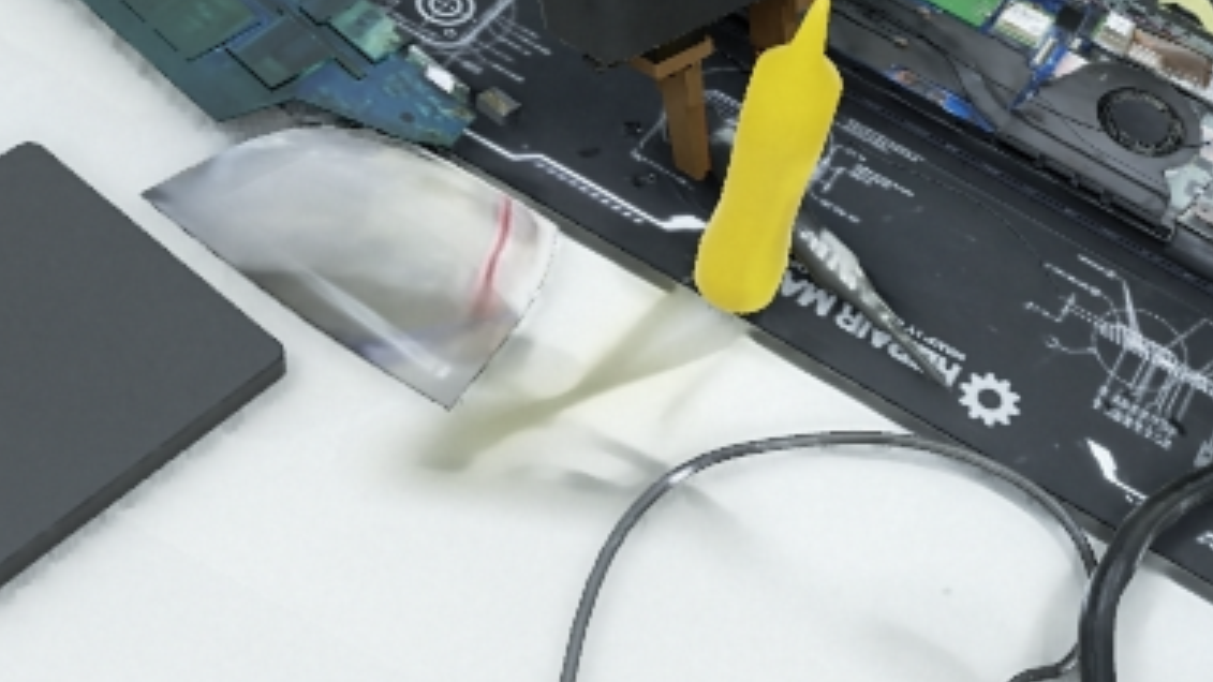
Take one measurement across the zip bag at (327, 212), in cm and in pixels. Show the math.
Real span ≈ 13.1 cm
Opposite edges: (225, 151), (517, 326)
Span in the image = √((517 - 225)² + (326 - 151)²) = 340 px
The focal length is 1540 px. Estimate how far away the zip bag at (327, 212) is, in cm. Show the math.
Depth = focal length · real span / span in the image = 1540 · 13.1 / 340 = 59.3 cm
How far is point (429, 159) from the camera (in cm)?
59.8
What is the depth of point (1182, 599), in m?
0.575
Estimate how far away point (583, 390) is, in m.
0.566
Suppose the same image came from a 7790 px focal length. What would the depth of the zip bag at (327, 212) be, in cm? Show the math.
Depth = focal length · real span / span in the image = 7790 · 13.1 / 340 = 300.1 cm
